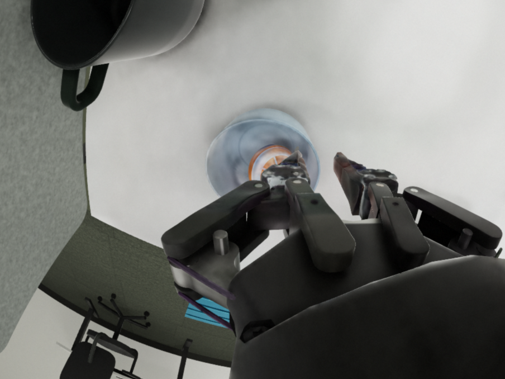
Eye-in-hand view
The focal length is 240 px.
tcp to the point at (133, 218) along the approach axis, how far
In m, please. 0.106 metres
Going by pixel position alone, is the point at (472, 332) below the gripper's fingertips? yes
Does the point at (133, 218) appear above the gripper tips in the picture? no
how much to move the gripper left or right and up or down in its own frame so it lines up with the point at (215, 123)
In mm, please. 105 millimetres left, 17 millimetres up
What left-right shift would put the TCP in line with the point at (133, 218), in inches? 10.8 inches left
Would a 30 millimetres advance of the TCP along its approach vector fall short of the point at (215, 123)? yes
